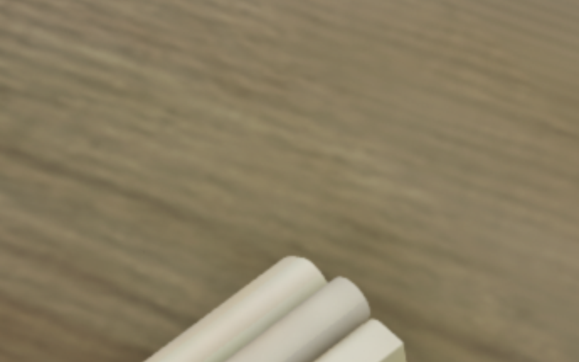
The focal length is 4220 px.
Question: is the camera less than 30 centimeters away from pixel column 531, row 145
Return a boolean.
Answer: false

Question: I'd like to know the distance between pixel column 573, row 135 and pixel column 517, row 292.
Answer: 3.7 centimeters

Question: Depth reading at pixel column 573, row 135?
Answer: 76.1 centimeters

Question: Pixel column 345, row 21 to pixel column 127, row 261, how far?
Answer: 6.8 centimeters

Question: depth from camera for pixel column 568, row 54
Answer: 77.2 centimeters

